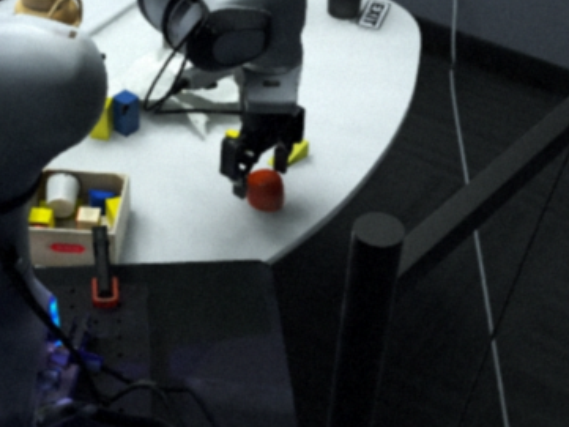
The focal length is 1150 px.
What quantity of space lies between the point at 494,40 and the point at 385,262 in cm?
255.1

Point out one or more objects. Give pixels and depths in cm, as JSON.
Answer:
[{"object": "red rounded toy", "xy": [265, 197], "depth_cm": 162.6}, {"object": "blue block", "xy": [122, 123], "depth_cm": 175.1}]

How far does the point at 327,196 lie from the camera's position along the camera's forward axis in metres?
1.68

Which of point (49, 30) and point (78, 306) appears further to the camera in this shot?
point (78, 306)

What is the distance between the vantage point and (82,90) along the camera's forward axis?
0.89 meters

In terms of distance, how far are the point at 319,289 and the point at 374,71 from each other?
72.1 centimetres

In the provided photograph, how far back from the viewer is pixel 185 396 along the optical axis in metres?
1.19

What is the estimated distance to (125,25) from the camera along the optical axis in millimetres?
2009

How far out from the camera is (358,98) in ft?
6.17

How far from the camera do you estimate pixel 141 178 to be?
66.46 inches

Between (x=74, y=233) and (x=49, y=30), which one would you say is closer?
(x=49, y=30)

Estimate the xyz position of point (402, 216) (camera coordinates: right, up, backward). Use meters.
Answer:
(0.282, -0.008, -2.745)

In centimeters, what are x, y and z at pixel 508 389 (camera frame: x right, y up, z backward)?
(45.5, -35.9, -234.5)

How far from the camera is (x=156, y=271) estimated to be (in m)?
1.33

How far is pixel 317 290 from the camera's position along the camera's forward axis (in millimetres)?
2533

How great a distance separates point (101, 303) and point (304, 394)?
1.10 metres

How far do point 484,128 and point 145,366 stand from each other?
2.00 metres

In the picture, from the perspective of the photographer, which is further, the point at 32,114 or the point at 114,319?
the point at 114,319
